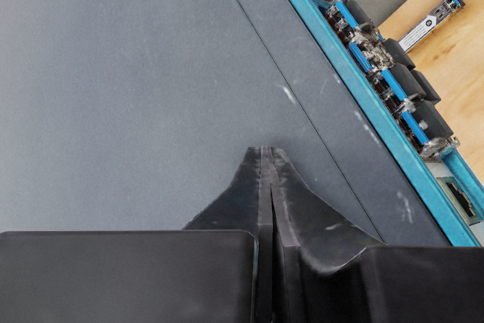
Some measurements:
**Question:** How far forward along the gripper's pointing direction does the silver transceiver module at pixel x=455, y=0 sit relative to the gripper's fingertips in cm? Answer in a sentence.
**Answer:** Ignoring sideways offset, the silver transceiver module at pixel x=455, y=0 is ahead of the fingertips along the gripper's pointing direction by 24.0 cm.

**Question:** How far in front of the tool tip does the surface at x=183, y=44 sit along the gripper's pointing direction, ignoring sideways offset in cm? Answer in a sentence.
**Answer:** Measured along the approach axis, the fingertips are short of the surface at x=183, y=44 by 6.2 cm.

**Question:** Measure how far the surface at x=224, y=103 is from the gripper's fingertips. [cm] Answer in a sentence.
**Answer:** The distance separating the surface at x=224, y=103 from the fingertips is 4.1 cm.

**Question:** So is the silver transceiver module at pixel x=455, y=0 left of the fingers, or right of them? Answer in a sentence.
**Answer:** To center on the silver transceiver module at pixel x=455, y=0, the arm must translate right.

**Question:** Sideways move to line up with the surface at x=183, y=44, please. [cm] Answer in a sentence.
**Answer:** The side-to-side move that centers the gripper on the surface at x=183, y=44 is 3.0 cm to the left.

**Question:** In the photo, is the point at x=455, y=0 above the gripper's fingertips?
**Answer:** Yes.

